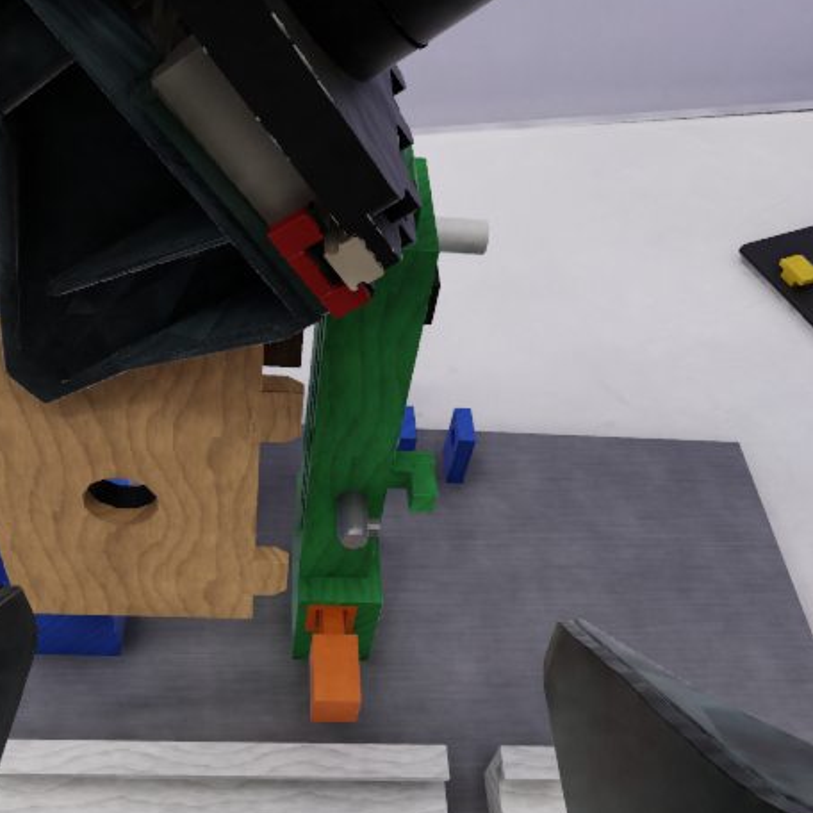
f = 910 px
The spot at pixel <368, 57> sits fourteen centimetres from the camera.
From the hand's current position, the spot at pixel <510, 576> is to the right.
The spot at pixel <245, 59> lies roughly eight centimetres from the fingertips.
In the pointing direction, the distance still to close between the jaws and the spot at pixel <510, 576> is sixteen centimetres.
